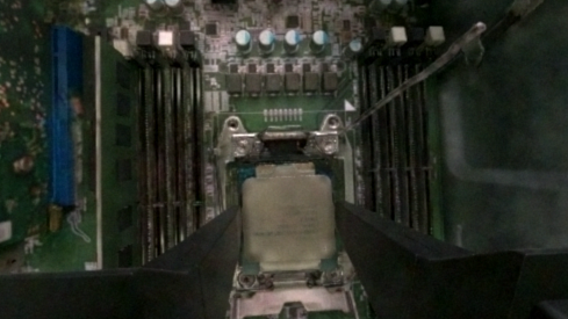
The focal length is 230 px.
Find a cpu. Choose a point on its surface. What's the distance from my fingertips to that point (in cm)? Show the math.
Where the fingertips would meet: pixel (285, 214), depth: about 11.0 cm
Cpu: pixel (307, 239), depth: about 10.6 cm
Ahead = object depth - fingertip depth = 10.6 - 11.0 = -0.4 cm
Right of the fingertips: about 1.0 cm
Down from the fingertips: about 1.1 cm
Total distance = sqrt(ahead^2 + right^2 + down^2) = sqrt((-0.4)^2 + 1.0^2 + 1.1^2) = 1.5 cm
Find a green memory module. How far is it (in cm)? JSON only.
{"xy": [110, 102], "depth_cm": 9.8}
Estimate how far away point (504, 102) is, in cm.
10.5
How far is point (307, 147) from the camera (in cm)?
12.5
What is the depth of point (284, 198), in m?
0.108
